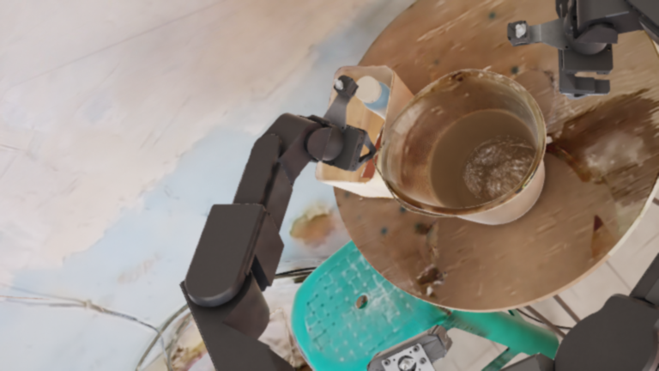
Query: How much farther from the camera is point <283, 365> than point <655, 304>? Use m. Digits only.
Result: 0.26
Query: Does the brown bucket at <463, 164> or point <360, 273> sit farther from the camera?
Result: point <360, 273>
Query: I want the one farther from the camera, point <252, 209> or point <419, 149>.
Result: point <419, 149>
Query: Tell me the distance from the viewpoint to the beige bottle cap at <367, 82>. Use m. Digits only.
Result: 2.11
